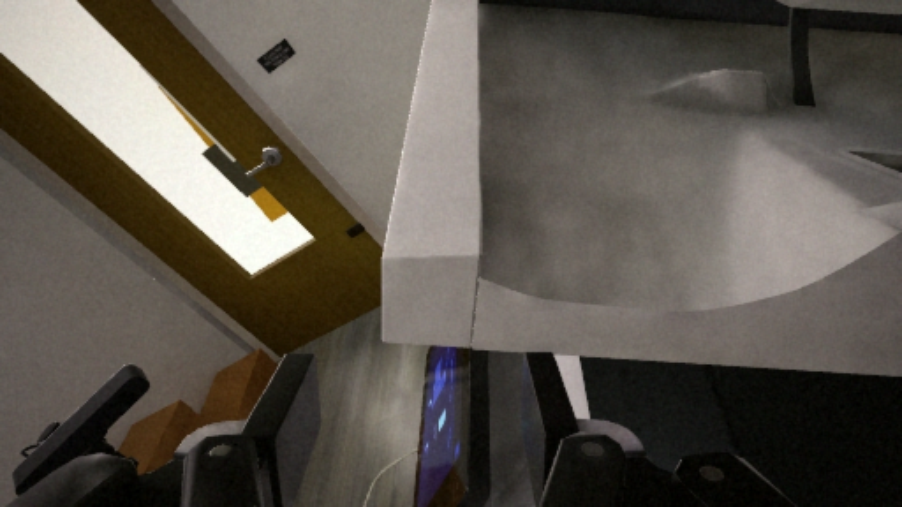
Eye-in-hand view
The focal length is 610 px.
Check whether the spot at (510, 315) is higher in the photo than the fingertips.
Yes
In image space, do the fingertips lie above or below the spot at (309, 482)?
Above
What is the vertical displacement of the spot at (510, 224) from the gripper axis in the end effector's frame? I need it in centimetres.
2.5 centimeters up
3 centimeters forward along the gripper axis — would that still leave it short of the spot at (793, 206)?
Yes
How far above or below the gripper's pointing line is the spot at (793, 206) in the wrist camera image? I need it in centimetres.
3.1 centimeters up
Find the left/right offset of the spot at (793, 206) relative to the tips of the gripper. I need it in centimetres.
12.3 centimeters to the right
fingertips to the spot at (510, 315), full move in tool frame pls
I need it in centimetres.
2.5 centimeters to the right, 0.5 centimeters up and 2.9 centimeters forward
